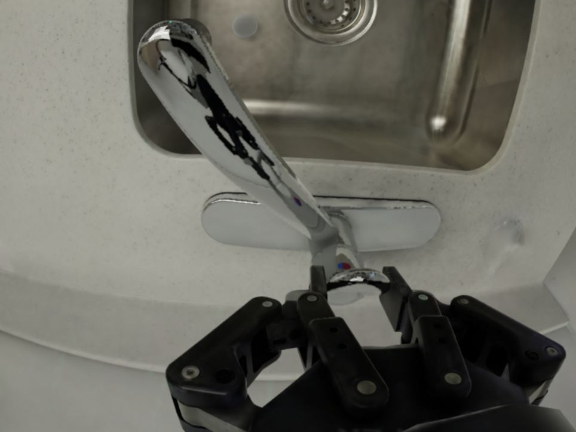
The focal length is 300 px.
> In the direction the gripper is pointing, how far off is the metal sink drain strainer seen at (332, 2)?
Approx. 0.212 meters.
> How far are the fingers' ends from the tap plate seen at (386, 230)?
Approx. 0.144 meters.
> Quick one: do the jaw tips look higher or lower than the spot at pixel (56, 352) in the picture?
Higher.
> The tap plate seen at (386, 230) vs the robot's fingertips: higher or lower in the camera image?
Higher.
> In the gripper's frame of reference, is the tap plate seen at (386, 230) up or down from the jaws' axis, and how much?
Down 0.011 meters.
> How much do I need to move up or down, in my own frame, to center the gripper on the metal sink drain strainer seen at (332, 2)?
Up 0.261 meters.
